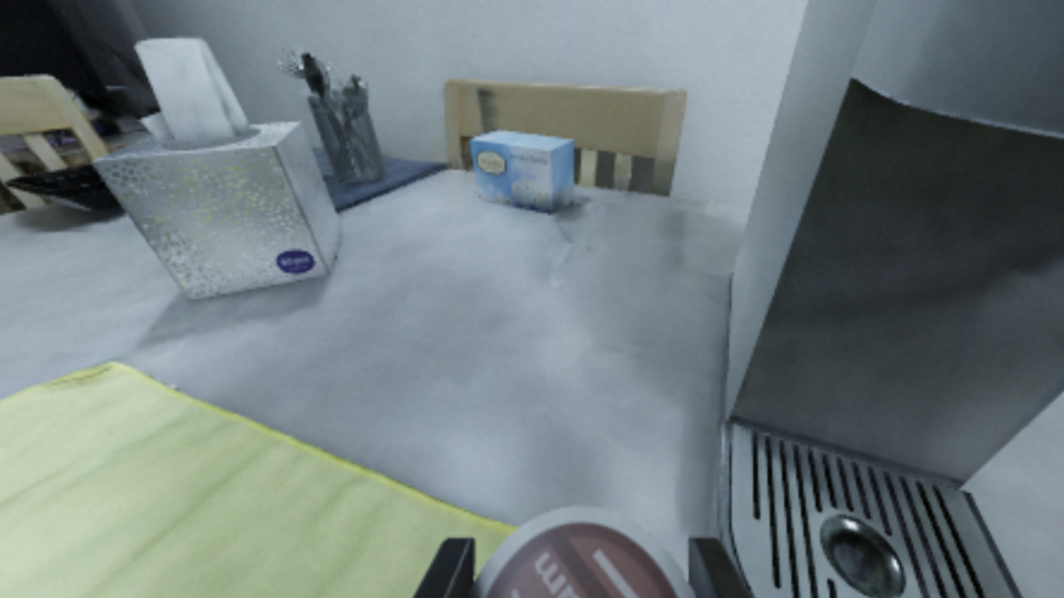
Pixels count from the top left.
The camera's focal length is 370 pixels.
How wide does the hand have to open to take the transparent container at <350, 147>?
7.3 centimeters

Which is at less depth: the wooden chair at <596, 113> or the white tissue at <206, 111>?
the white tissue

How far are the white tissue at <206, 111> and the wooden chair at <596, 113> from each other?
45.7 centimeters

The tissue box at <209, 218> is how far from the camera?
31.0 centimeters

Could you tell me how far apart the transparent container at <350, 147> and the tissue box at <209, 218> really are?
27.8 centimeters

